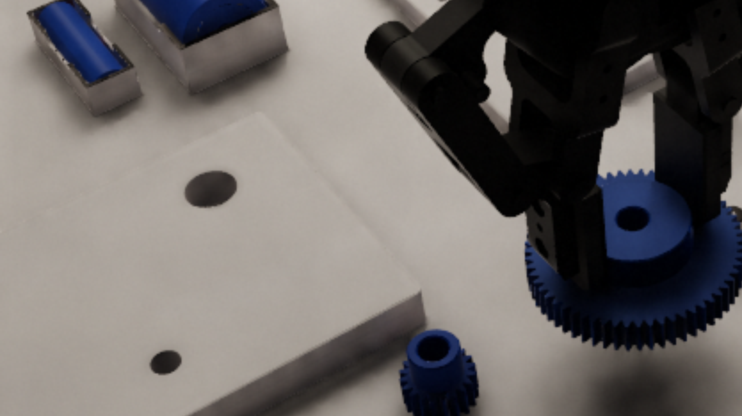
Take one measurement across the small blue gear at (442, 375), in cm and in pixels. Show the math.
True span: about 2.2 cm
Endpoints: (400, 384), (476, 369)
Span in pixels = sqrt((476 - 400)^2 + (384 - 369)^2) = 77 px
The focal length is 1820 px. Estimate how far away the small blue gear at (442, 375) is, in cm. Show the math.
Depth = focal length * true span / span in pixels = 1820 * 2.2 / 77 = 52.0 cm
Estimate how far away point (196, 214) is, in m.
0.574
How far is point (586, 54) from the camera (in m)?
0.434
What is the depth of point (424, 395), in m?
0.518
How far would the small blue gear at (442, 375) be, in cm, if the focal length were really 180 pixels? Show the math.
Depth = focal length * true span / span in pixels = 180 * 2.2 / 77 = 5.1 cm
